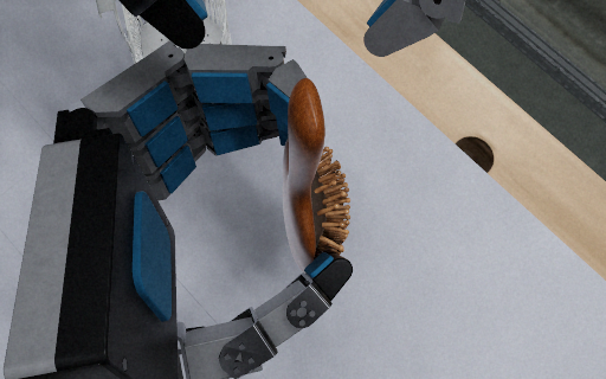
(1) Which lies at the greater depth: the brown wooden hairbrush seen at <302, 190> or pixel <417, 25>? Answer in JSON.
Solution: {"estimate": "brown wooden hairbrush seen at <302, 190>"}
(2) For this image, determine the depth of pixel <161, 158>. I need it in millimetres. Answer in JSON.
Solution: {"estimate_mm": 304}
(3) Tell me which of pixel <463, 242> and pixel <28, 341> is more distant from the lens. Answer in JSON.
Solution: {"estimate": "pixel <463, 242>"}
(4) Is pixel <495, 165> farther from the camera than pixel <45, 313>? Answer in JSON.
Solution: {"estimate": true}
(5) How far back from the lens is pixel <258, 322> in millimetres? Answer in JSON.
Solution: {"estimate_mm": 293}
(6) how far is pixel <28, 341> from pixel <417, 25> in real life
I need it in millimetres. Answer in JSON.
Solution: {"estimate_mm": 191}
